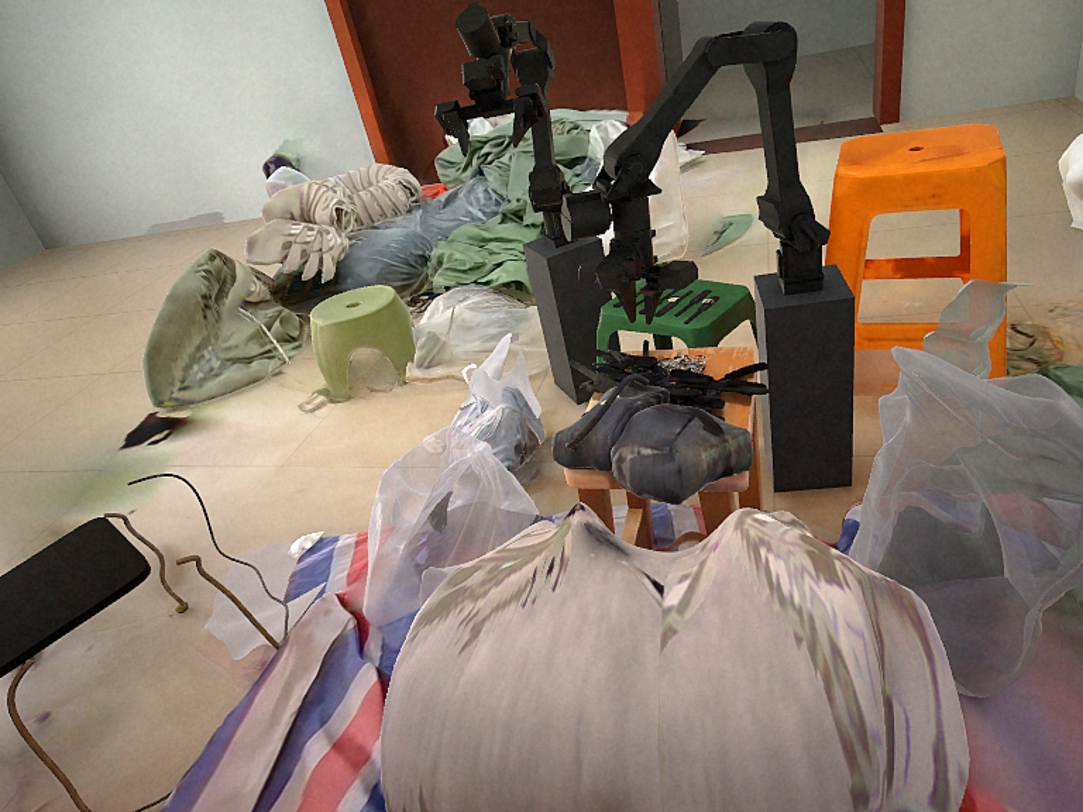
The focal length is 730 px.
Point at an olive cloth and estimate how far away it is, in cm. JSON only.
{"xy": [222, 308], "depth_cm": 235.7}
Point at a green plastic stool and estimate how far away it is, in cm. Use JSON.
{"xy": [391, 320], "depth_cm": 203.6}
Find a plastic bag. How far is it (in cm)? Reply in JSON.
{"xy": [504, 427], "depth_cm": 150.4}
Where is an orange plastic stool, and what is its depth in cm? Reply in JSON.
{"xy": [928, 157], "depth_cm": 138.6}
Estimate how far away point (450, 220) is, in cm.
291.1
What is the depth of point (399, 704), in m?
0.804
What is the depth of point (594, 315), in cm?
171.1
